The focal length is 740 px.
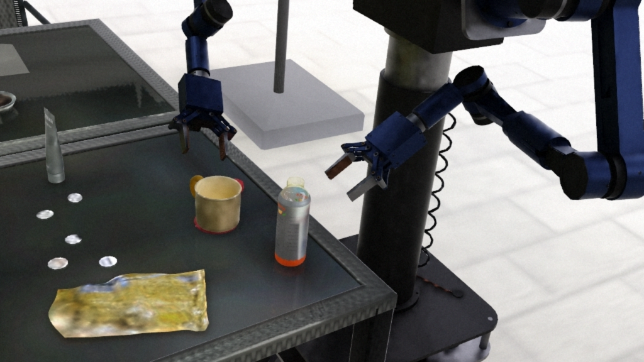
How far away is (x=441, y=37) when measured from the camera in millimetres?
1402

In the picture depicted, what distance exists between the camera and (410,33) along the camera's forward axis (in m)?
1.46

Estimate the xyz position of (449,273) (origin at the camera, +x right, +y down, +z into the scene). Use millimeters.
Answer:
(349, 251, 2006)

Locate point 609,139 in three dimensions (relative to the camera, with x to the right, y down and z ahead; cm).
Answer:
(44.5, -6.5, 114.0)

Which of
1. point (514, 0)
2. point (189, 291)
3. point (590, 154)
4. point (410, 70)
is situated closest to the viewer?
point (590, 154)

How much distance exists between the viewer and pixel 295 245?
53.32 inches

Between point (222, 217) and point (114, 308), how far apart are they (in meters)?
0.29

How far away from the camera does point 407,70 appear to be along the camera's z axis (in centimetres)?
154.2

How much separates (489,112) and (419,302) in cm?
69.5

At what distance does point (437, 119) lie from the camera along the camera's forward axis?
138.6 cm

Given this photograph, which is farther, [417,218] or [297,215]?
[417,218]

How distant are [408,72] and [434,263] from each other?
0.69 metres

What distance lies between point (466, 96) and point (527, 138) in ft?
0.71

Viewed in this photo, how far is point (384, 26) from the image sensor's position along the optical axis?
5.014ft

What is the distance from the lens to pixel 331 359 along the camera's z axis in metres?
1.69

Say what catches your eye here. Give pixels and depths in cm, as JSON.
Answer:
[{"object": "grey drink bottle", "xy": [288, 216], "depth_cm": 132.3}, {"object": "yellow snack packet", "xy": [94, 306], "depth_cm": 122.2}, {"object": "grey tube", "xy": [53, 151], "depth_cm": 152.7}, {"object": "beige mug", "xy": [210, 202], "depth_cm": 141.5}]

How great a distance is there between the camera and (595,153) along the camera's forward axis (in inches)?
43.97

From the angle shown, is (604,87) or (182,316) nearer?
(604,87)
